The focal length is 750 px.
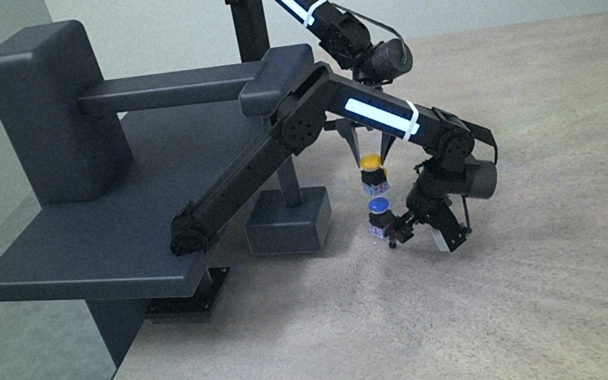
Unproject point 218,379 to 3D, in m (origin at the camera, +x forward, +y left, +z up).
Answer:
(1.189, 0.136, -0.301)

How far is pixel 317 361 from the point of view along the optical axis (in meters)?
1.175

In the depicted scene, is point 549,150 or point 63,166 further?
point 549,150

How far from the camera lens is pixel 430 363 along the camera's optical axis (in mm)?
1120

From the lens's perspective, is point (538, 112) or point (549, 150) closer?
point (549, 150)

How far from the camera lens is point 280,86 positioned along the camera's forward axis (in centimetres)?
121.7

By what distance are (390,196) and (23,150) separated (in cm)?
71.4

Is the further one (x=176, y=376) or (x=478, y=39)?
(x=478, y=39)

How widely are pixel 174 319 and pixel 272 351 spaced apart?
0.173m

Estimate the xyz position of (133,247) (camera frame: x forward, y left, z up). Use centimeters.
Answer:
(123.9, 28.2, -9.6)

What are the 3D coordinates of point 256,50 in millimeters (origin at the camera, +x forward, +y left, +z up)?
(1510, 97, 281)

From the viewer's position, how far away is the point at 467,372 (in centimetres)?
109.0

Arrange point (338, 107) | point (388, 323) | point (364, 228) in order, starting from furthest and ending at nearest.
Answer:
point (364, 228)
point (388, 323)
point (338, 107)

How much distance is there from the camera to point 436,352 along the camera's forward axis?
1.137m

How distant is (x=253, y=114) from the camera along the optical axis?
1238 mm

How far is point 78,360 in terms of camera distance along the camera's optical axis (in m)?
2.491

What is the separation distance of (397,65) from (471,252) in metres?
0.355

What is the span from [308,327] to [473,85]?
90.7 centimetres

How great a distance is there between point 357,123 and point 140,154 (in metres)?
0.468

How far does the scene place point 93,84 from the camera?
140.9 centimetres

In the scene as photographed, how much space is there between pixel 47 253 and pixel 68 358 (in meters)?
1.356

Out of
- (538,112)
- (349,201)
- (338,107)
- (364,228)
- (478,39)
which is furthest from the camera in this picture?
(478,39)

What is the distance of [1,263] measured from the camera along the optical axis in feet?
4.221
